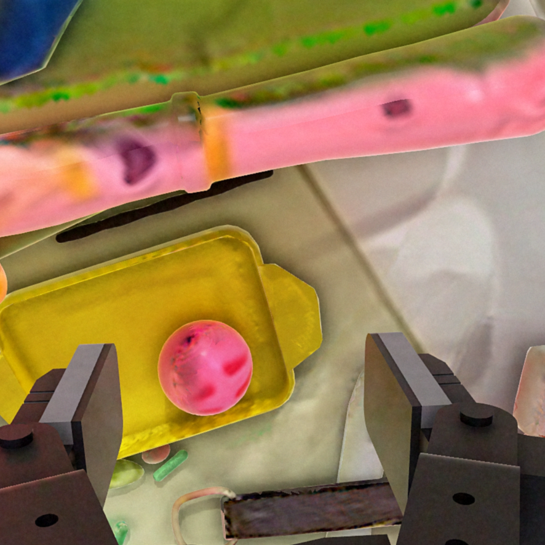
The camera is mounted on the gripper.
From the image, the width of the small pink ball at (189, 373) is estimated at 3.3 centimetres.
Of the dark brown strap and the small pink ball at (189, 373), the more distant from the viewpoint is the dark brown strap.
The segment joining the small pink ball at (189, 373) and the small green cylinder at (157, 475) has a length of 6.8 centimetres.
